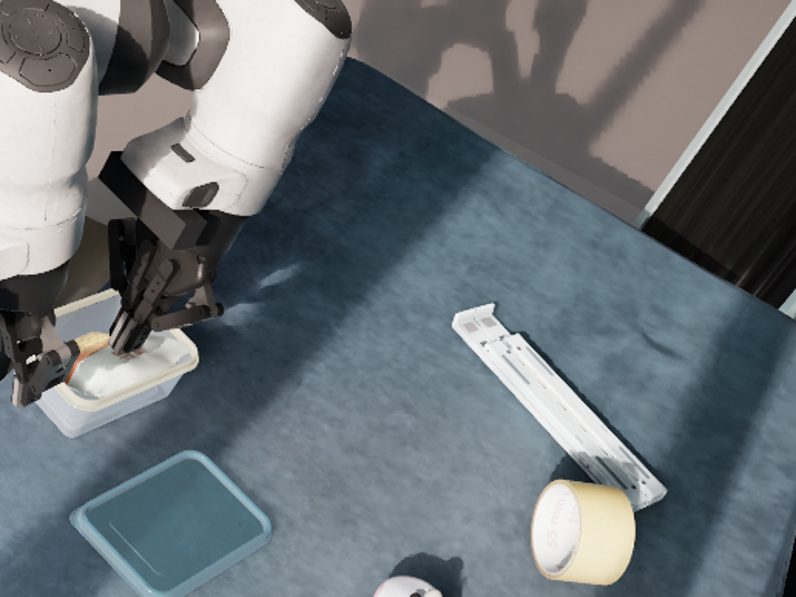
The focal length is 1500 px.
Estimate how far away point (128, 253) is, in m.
1.249
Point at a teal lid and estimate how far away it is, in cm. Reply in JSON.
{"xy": [199, 528], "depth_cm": 124.3}
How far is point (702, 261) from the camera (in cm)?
221.3
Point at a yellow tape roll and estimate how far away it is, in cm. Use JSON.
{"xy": [583, 523], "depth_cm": 130.4}
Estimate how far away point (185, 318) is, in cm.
120.7
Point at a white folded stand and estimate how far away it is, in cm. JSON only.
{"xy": [574, 420], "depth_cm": 151.1}
